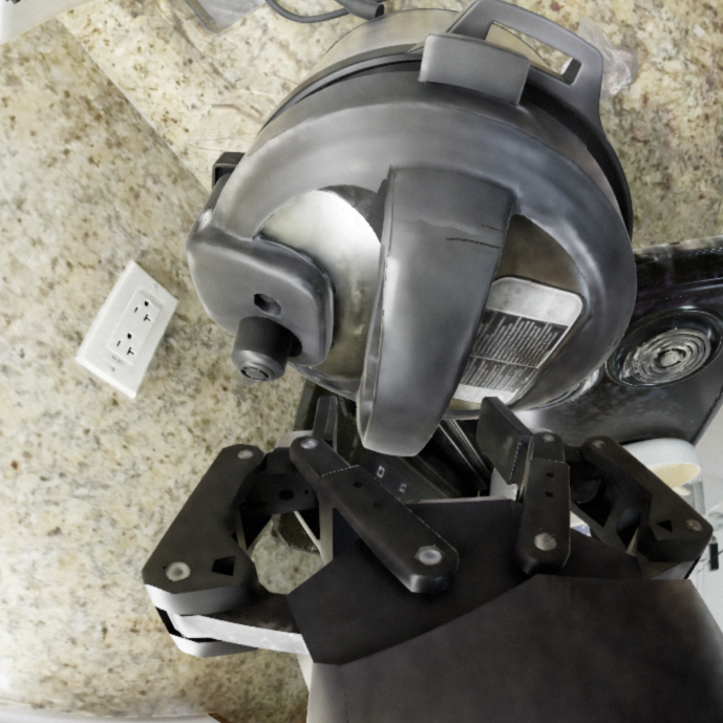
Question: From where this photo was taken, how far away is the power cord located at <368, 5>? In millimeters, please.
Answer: Approximately 207 mm.

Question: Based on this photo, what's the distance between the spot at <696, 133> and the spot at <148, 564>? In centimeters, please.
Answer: Approximately 48.5 cm.

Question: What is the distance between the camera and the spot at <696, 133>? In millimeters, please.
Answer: Approximately 239 mm.

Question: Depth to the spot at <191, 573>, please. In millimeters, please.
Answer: Approximately 65 mm.

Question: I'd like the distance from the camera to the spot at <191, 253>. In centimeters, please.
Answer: Approximately 17.2 cm.

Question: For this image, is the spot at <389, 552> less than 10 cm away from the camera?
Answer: Yes.

